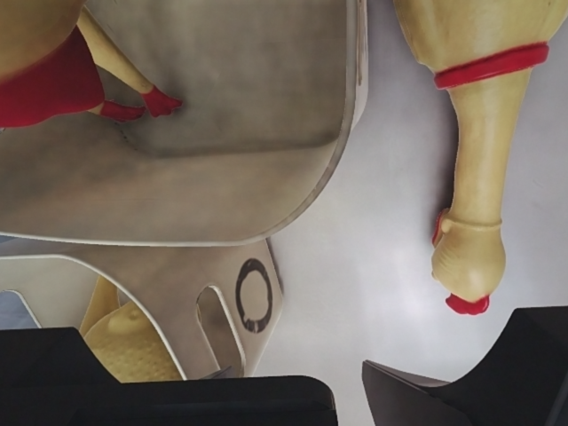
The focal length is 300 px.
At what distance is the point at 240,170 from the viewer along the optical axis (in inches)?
7.80

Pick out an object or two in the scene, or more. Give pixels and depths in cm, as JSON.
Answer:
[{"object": "yellow rubber chicken", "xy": [467, 62], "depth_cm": 14.0}]

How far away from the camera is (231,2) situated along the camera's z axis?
214 millimetres

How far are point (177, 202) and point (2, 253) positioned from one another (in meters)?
0.116

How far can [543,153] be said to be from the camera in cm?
18.4

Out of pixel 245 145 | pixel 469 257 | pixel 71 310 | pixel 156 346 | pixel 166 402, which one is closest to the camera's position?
pixel 166 402

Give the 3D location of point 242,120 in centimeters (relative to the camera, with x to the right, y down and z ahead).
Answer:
(-3.3, -7.6, 24.5)

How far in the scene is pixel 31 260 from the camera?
30.3cm

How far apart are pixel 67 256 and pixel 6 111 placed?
110 mm

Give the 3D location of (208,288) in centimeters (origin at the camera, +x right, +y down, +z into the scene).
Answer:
(-8.4, 8.5, 33.7)

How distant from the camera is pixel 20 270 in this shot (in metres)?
0.297

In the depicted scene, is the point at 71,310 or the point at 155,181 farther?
the point at 71,310

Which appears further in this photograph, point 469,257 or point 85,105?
point 469,257

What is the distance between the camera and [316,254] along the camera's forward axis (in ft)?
0.899

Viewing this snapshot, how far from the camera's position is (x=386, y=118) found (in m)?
0.210

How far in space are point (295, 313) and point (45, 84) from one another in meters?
0.285

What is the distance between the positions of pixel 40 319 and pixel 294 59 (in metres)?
0.348

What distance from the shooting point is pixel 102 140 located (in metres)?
0.262
